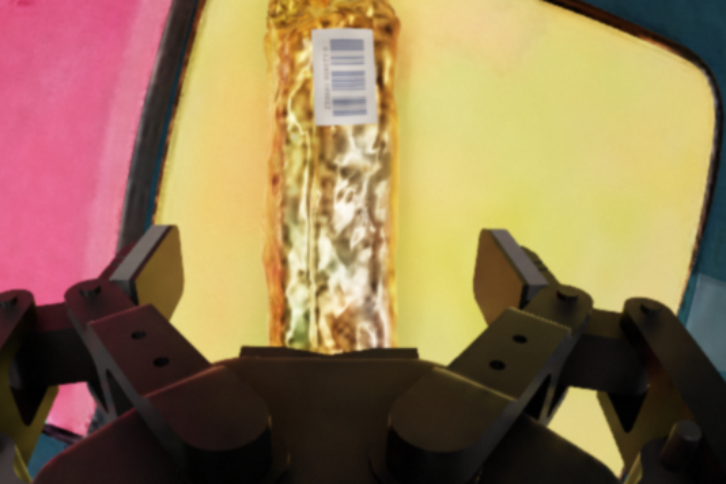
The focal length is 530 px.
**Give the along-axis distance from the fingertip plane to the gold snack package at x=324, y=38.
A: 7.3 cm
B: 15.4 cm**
A

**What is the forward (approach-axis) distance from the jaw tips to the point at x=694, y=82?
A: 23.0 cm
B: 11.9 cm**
B

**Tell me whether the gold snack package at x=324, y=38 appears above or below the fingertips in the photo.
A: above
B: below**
A

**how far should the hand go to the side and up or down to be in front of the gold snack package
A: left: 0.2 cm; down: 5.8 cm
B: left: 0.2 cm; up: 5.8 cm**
B

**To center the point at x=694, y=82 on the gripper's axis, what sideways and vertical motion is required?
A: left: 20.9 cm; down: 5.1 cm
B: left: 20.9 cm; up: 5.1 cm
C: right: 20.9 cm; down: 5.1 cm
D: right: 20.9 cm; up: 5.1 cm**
D

